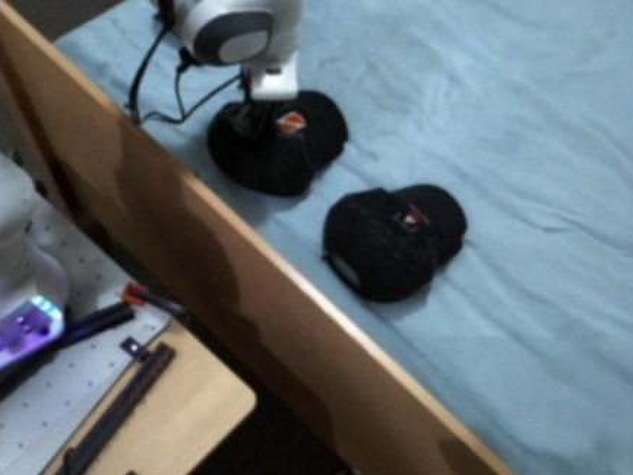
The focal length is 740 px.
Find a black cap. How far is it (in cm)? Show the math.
Pixel: (370, 233)
Endpoints: (351, 192), (434, 275)
Span in the image = √((434 - 351)² + (275 - 192)²) = 117 px
Physical span ≈ 19.6 cm
Depth = focal length · physical span / span in the image = 740 · 19.6 / 117 = 124.0 cm
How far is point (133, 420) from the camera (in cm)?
106.9
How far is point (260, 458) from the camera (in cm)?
187.6
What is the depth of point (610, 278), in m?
1.310
